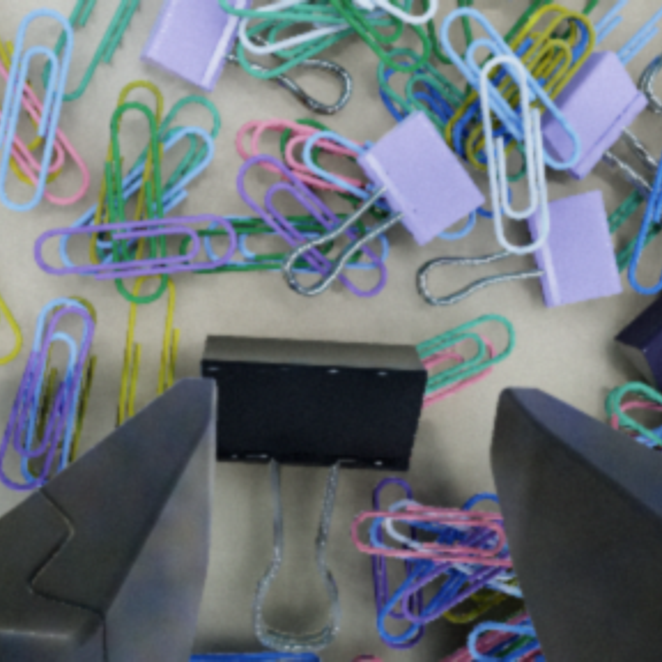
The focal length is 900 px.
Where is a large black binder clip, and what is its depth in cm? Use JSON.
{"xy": [355, 401], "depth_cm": 12.8}
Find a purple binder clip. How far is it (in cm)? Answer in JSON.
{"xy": [582, 272], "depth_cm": 13.8}
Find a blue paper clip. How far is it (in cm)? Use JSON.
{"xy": [470, 12], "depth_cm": 12.8}
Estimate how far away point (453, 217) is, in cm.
13.0
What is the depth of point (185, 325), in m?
0.14
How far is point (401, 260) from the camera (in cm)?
14.1
